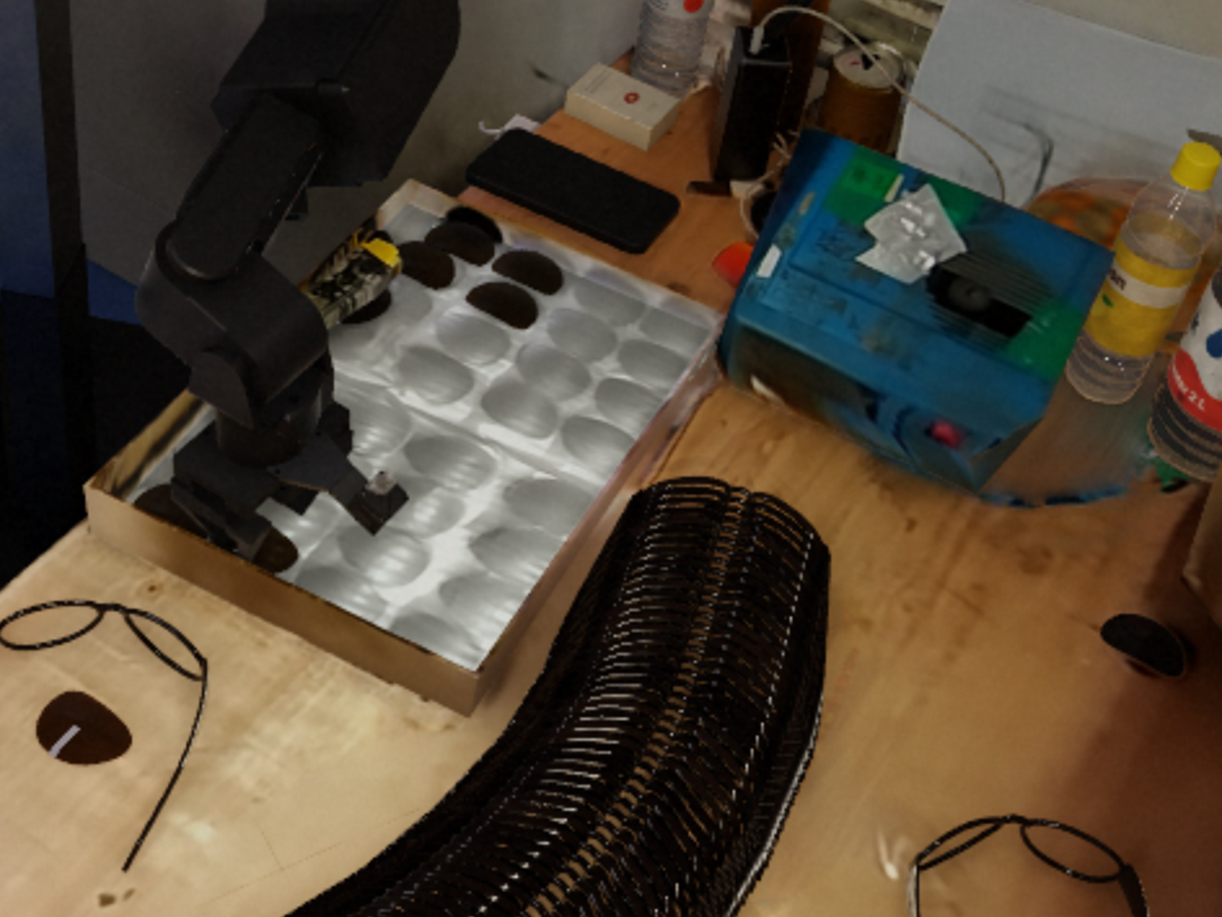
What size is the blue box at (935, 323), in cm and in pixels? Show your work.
Real size ≈ 24.2 cm
Endpoints: (756, 245), (1058, 377)
Size in pixels = √((1058 − 756)² + (377 − 245)²) = 330 px
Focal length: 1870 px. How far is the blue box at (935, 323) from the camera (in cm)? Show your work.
Depth = focal length × real size / size in pixels = 1870 × 24.2 / 330 = 137.1 cm
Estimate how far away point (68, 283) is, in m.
1.649
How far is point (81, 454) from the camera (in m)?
1.805
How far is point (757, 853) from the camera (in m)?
1.114
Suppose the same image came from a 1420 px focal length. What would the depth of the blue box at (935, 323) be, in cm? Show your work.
Depth = focal length × real size / size in pixels = 1420 × 24.2 / 330 = 104.1 cm
